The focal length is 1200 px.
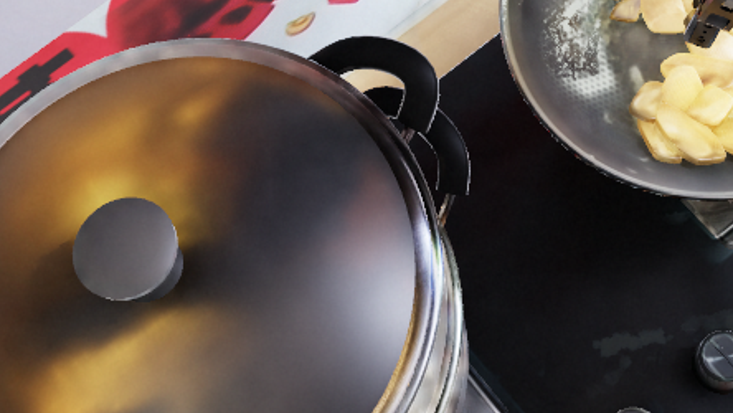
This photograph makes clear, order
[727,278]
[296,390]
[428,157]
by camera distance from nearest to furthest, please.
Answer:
[296,390], [727,278], [428,157]

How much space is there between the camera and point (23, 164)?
0.730m

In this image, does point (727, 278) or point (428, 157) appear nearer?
point (727, 278)

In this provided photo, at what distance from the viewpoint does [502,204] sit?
1.017 m

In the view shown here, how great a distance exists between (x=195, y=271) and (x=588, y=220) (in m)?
0.436

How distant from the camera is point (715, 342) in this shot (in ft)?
2.983

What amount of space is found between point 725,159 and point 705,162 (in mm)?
24

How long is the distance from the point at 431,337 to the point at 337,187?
10.1 centimetres

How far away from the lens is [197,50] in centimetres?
74.7

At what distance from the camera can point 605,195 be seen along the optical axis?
1.002 metres

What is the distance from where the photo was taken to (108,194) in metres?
0.694

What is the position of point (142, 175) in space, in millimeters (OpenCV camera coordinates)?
(-127, -18, 694)

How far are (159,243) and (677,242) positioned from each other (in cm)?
50.3

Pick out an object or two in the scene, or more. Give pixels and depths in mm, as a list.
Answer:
- steamer pot lid (241, 291): 659 mm

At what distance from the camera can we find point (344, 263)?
2.187ft

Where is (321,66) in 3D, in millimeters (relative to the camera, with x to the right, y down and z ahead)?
(-28, -85, 731)

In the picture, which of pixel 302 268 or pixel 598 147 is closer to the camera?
pixel 302 268

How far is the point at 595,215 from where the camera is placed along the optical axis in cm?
99.8
